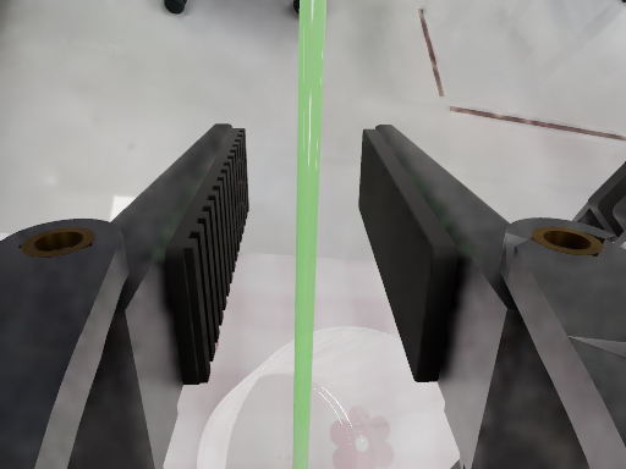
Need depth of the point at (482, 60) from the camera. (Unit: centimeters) about 164 centimetres
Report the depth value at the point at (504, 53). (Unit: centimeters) about 170 centimetres
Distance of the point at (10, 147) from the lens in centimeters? about 103 centimetres
